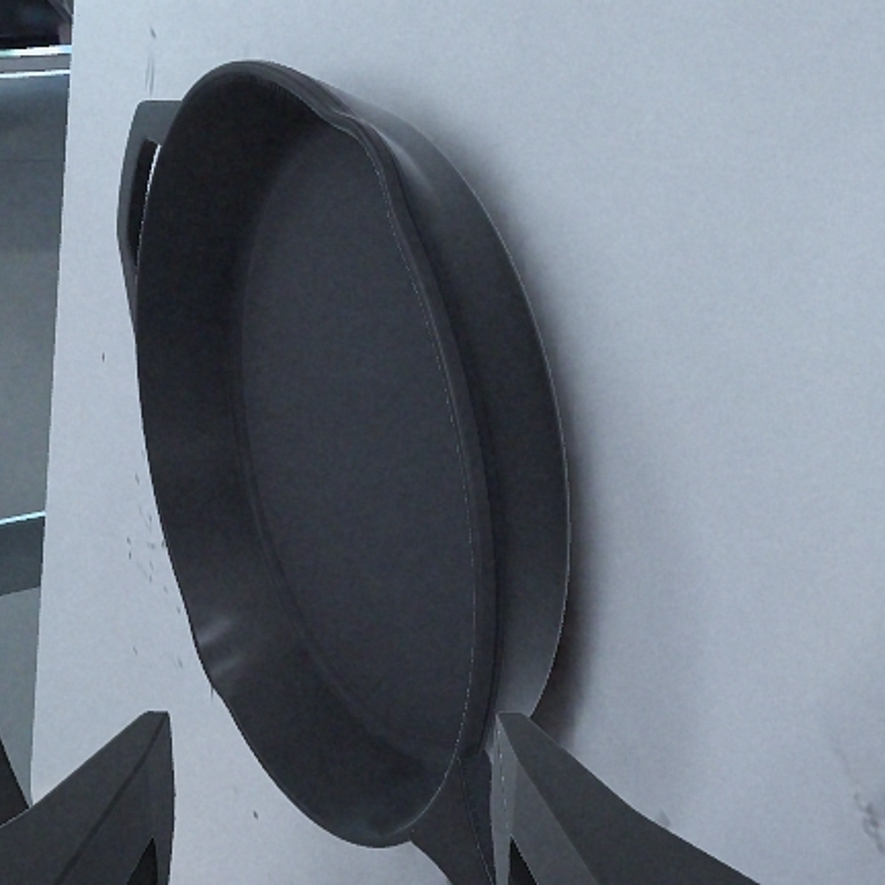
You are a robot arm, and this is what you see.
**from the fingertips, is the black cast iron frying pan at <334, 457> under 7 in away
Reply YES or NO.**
NO

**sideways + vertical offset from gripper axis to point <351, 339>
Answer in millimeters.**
It's 5 mm right and 37 mm down in the gripper's frame.

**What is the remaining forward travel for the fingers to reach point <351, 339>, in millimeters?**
242 mm more.

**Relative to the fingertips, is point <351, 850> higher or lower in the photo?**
Point <351, 850> is lower in the photo.

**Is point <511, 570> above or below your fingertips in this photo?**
Point <511, 570> appears above the fingertips in the photo.

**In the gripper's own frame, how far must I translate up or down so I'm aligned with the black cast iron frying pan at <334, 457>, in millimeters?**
Move 79 mm down.

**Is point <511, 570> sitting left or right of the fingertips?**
Right, judging by the image.

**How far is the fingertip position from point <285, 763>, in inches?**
10.8 in in a straight line.

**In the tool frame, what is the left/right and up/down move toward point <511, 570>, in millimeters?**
It's 39 mm right and 49 mm down.

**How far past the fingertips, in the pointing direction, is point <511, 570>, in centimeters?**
Approx. 12.7 cm.

